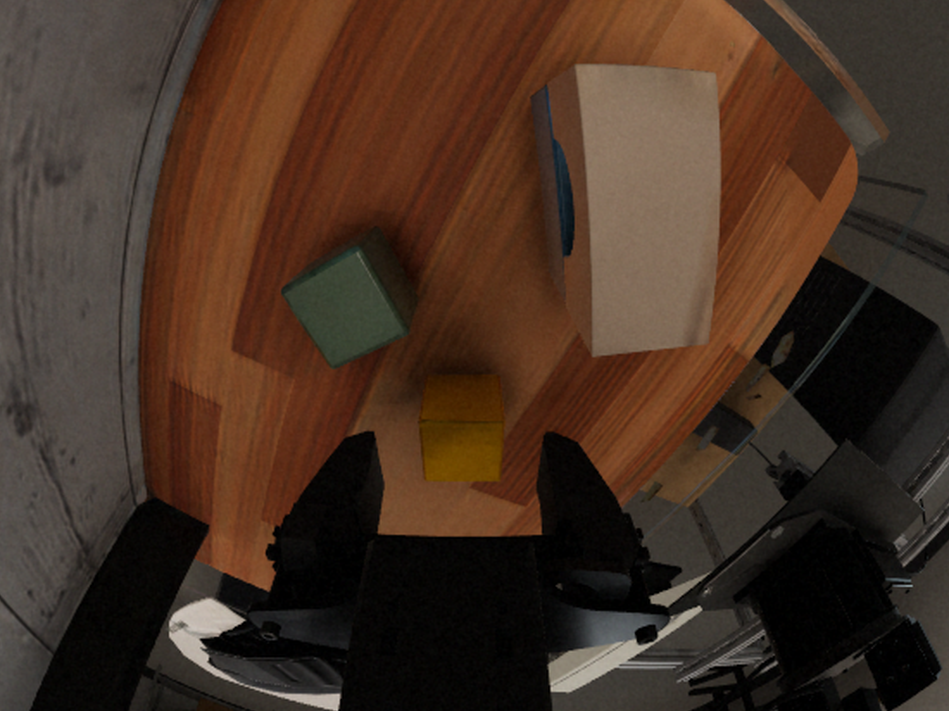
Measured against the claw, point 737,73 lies right.
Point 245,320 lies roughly 10 cm from the fingertips.
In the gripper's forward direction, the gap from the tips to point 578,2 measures 3 cm.
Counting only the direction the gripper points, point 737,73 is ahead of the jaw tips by 3 cm.
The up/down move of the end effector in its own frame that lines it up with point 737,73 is 13 cm up.
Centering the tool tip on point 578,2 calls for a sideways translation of 4 cm to the right.
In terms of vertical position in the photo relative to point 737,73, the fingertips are further down.
